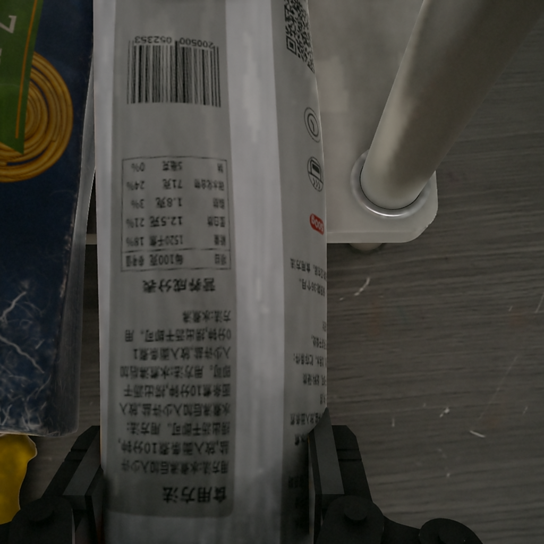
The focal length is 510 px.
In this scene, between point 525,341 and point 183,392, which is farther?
point 525,341

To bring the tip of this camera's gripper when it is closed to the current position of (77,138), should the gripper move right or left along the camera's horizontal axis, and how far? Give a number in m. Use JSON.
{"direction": "left", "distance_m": 0.052}

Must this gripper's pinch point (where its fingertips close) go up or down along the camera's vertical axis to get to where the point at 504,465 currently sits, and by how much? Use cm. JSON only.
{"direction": "down", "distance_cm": 4.2}

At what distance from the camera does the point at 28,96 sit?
17.3cm

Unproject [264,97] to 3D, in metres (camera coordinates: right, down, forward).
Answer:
(-0.002, -0.050, 0.146)

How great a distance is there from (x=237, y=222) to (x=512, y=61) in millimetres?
237

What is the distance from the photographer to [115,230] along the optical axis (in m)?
0.130

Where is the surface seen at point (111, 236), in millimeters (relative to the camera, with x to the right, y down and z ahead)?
(-41, -9, 130)

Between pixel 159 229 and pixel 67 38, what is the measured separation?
0.336 ft

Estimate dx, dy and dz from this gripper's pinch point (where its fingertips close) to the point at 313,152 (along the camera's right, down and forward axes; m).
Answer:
(0.028, -0.087, 0.007)

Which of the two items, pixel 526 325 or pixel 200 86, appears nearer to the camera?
pixel 200 86

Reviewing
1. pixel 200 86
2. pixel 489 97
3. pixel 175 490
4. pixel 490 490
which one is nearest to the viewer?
pixel 175 490

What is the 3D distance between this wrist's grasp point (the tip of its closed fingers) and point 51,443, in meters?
0.140

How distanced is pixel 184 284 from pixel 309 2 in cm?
15.9

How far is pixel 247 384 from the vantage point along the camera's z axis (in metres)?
0.124

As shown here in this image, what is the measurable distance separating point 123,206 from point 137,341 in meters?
0.035

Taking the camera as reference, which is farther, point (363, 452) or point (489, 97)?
point (489, 97)

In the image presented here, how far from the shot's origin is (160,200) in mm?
130

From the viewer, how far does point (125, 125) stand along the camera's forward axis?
0.134 meters

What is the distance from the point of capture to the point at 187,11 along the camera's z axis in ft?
0.464

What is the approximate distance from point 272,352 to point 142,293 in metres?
0.036

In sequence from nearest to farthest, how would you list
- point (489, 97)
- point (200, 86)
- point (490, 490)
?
point (200, 86) < point (490, 490) < point (489, 97)

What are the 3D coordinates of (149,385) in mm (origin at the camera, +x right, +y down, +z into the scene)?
(-29, 27, 122)

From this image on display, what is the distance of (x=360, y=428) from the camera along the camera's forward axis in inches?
9.69

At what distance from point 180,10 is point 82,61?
6.1 centimetres

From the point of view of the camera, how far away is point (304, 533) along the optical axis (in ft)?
0.426

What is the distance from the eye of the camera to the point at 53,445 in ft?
0.813
